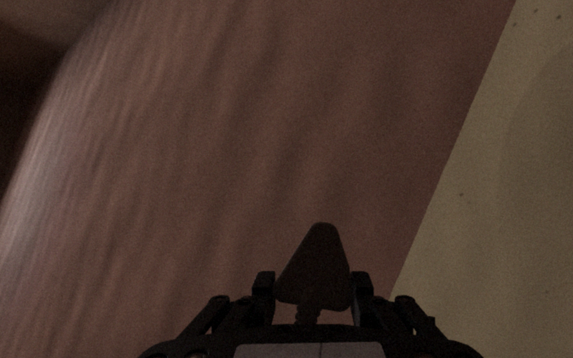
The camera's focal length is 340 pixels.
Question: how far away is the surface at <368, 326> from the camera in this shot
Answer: About 125 millimetres

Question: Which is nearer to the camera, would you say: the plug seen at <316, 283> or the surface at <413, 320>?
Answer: The surface at <413, 320>

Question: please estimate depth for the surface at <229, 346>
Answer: About 97 millimetres

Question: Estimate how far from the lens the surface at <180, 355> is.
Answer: About 94 millimetres

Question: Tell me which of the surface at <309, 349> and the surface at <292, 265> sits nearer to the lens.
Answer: The surface at <309, 349>

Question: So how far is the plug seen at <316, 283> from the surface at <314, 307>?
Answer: About 10 millimetres

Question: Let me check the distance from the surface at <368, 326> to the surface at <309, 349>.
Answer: About 41 millimetres

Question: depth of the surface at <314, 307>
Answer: About 145 millimetres

